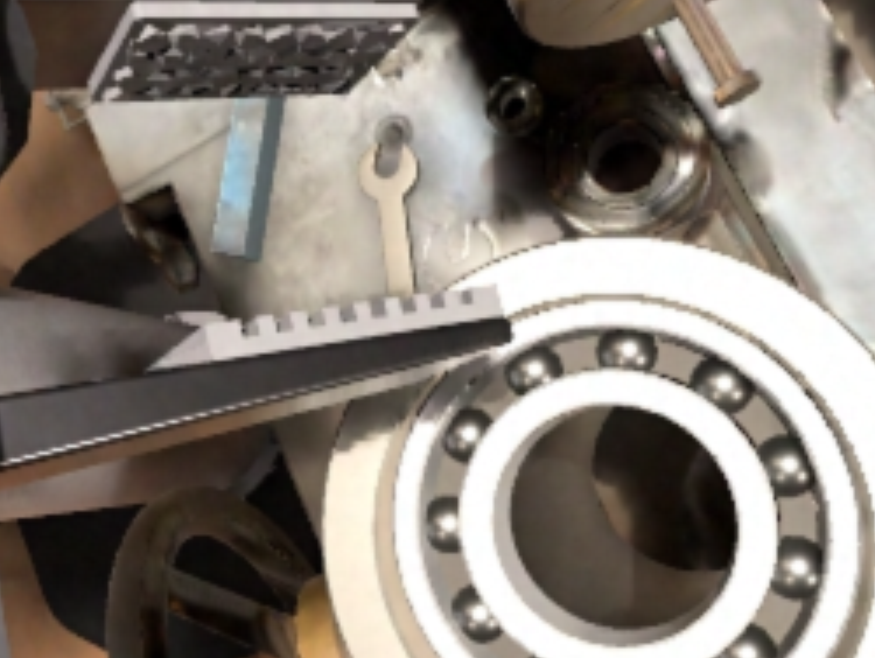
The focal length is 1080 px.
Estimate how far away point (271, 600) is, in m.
1.108
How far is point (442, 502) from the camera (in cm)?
17.9
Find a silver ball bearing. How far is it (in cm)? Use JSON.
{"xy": [453, 481], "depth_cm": 18.2}
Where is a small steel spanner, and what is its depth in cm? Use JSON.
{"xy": [397, 274], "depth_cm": 37.0}
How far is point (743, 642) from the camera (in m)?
0.161
